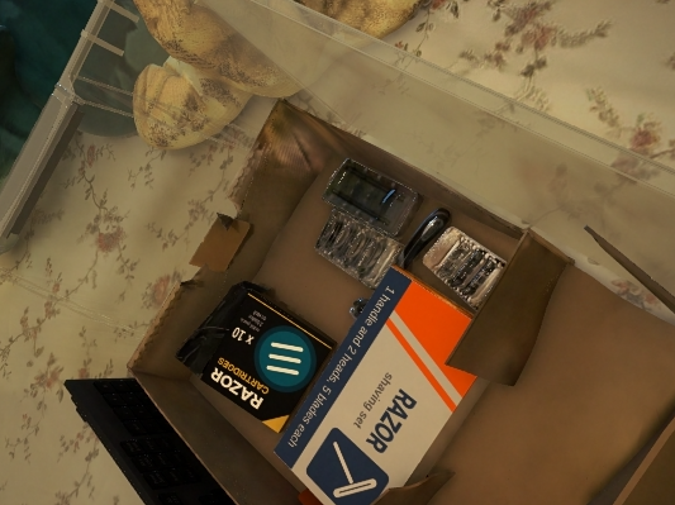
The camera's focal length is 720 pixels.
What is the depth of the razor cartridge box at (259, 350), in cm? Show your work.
Actual size ~ 11.3 cm
Edges: (209, 316), (310, 385)
Apparent size = sqrt((310 - 209)**2 + (385 - 316)**2) = 122 px
Distance from the camera = focal length * actual size / apparent size = 720 * 11.3 / 122 = 66.7 cm
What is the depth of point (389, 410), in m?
0.56
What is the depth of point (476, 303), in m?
0.56
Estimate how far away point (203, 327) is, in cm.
66.1
